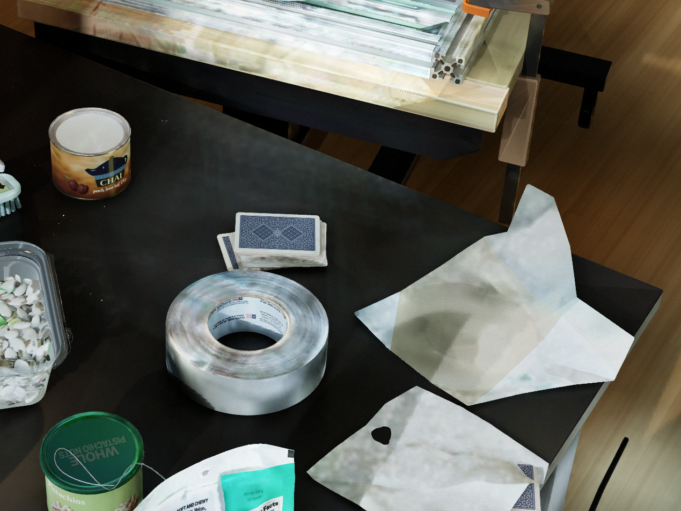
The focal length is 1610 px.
**So how far away from us is the orange tin at (x=95, y=172) in this picture? [m] Roughly is fine. Answer in a sentence.**
From where the picture was taken, the orange tin at (x=95, y=172) is about 1.7m away.

**So how far away from us is the flat napkin at (x=452, y=478) in this picture? [m] Roughly is fine. Answer in a sentence.**
Seen from the camera, the flat napkin at (x=452, y=478) lies at a depth of 1.4m.

**Which of the paper sheet at (x=506, y=290) or the spot at pixel (x=138, y=455) is the shorter distance from the camera? Answer in a sentence.**
The paper sheet at (x=506, y=290) and the spot at pixel (x=138, y=455) differ in depth, and the closer of them is the spot at pixel (x=138, y=455).

**Given the spot at pixel (x=612, y=338) and the spot at pixel (x=94, y=57), return the one farther from the camera. Answer in a sentence.**
When the spot at pixel (x=612, y=338) and the spot at pixel (x=94, y=57) are compared by camera distance, the farther is the spot at pixel (x=94, y=57).

**Estimate the distance from the camera to the tape roll at (x=191, y=318). [m] Roughly is fine. Answer in a sentence.**
The z-distance from the camera to the tape roll at (x=191, y=318) is 1.5m.

**Report the depth value at the spot at pixel (x=555, y=481). [m] Roughly is fine. Answer in a sentence.**
From the viewpoint of this photo, the spot at pixel (x=555, y=481) is 1.8m away.

**Depth reading at the spot at pixel (x=400, y=157)? [m] Roughly is fine. Answer in a sentence.**
The spot at pixel (x=400, y=157) appears at a camera distance of 2.9m.

